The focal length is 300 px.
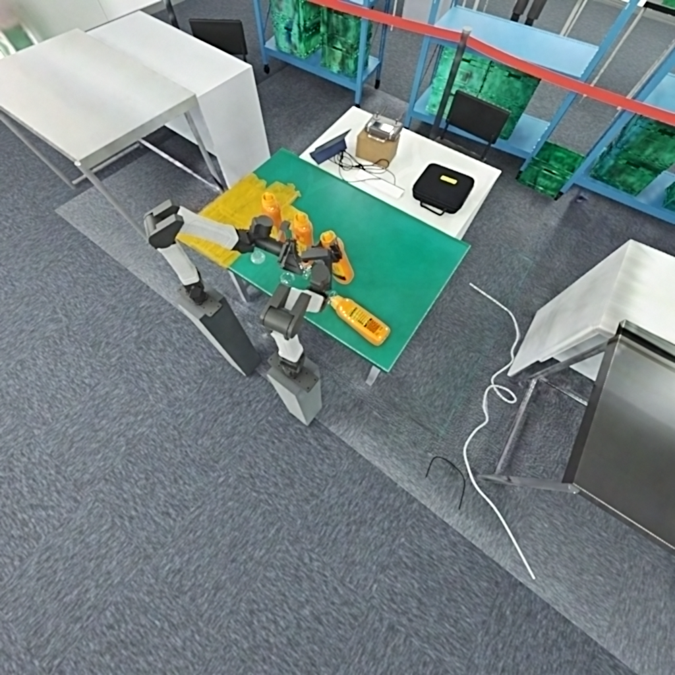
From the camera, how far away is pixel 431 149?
5.845 ft

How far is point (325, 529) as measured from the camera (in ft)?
5.229

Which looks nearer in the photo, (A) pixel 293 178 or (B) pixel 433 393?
(A) pixel 293 178

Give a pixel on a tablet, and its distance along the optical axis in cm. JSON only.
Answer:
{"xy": [331, 146], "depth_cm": 167.9}

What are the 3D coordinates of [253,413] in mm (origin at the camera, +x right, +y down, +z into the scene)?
(-517, 468, 1826)

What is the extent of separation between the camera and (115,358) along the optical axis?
6.357 ft

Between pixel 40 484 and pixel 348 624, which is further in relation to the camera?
pixel 40 484

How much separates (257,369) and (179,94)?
1749 mm

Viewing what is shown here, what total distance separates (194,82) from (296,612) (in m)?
3.156

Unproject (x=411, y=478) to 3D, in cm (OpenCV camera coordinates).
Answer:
(42.7, 81.3, 170.9)

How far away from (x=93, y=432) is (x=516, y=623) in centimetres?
248.2

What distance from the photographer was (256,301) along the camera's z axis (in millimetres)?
2146

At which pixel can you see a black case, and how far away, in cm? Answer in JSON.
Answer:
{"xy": [442, 188], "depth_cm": 151.6}

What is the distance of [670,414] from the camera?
113.7 cm

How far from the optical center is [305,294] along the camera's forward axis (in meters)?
0.768

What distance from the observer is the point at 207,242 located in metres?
1.414

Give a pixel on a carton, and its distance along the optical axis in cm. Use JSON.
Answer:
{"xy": [362, 151], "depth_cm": 168.2}

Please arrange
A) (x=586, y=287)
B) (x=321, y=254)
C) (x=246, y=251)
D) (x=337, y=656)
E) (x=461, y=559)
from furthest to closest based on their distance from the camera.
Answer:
(x=586, y=287) → (x=461, y=559) → (x=337, y=656) → (x=246, y=251) → (x=321, y=254)

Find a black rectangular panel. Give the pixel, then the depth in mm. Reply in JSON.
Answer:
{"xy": [469, 105], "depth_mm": 2009}

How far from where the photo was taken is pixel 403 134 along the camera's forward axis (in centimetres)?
183.3

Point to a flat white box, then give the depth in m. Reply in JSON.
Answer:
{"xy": [389, 187], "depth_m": 1.621}

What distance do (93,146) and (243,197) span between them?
879mm

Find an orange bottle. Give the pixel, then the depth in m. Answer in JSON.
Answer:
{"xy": [376, 335], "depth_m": 1.180}
